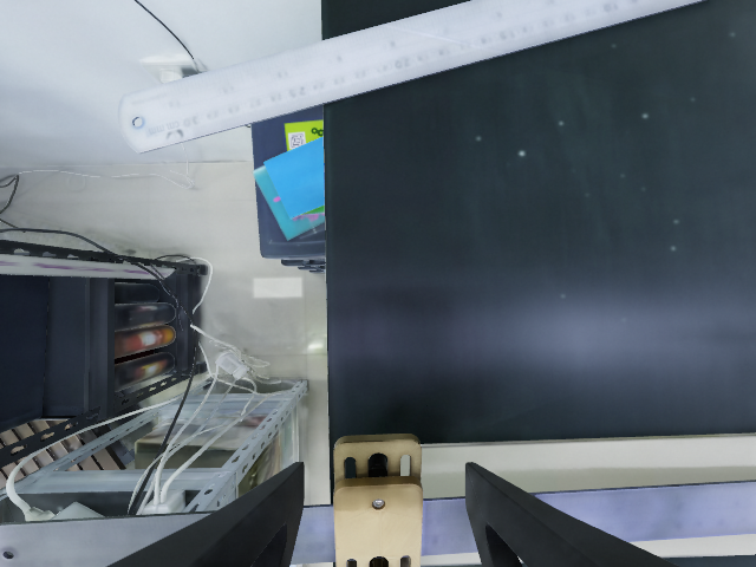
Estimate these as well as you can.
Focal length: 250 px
Pixel [200, 118]: left or right of the hand? Tell me briefly.

Pixel [200, 118]? left.

what's the side-to-side gap from the fingers to the ruler located at [357, 52]
Answer in centimetres. Tell me briefly.

Estimate: 1.2cm to the left.

What three-part shift, in the hand's frame, reaches pixel [220, 84]? Answer in centimetres. Tell me briefly.

7.4cm to the left, 15.4cm up and 3.2cm forward to reach pixel [220, 84].

how far in front of the tool tip is the ruler located at [357, 52], along the approach
Answer in centimetres. Tell me briefly.

The ruler located at [357, 52] is 3.2cm ahead.

